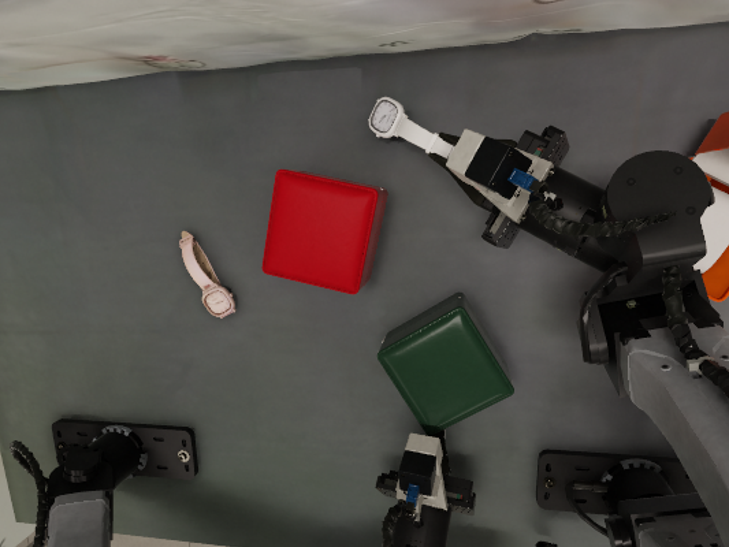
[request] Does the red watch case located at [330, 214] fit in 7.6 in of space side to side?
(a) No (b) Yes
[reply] b
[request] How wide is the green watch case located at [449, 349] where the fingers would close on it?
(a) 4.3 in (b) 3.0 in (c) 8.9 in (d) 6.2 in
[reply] a
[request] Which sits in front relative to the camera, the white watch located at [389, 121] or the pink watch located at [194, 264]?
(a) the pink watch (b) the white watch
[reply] b
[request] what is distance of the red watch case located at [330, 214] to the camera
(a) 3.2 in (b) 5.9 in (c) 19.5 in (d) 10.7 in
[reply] c
